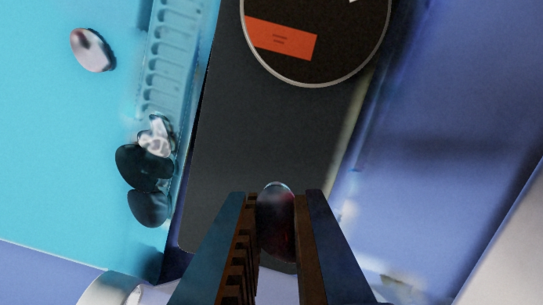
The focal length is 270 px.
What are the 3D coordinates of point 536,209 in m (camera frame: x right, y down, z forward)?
(0.106, 0.023, 0.104)

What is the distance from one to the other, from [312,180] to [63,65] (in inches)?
4.59

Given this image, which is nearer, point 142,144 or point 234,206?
point 234,206

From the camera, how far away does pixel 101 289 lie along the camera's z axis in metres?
0.112

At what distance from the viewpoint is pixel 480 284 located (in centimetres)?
11.8

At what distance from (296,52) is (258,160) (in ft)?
0.161

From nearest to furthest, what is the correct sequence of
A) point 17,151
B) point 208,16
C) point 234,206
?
point 234,206
point 208,16
point 17,151

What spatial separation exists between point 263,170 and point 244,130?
20 mm

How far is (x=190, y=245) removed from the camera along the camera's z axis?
135 mm

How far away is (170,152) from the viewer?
0.121 m

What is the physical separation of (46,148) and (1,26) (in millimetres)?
52

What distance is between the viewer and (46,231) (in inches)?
5.56

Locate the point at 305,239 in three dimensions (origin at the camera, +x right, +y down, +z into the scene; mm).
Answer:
(6, 16, 48)

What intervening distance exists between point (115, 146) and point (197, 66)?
53 millimetres

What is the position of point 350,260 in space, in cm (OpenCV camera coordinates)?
(1.2, 1.7, 4.2)

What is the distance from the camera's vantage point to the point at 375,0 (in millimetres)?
88

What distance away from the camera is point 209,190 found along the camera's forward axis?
12.6 centimetres

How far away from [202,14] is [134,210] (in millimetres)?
90

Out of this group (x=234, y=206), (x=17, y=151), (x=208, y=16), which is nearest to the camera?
(x=234, y=206)

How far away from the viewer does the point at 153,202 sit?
0.413 ft

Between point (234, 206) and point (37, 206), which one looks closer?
point (234, 206)

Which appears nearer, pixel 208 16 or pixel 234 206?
pixel 234 206

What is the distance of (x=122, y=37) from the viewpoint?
4.50 inches
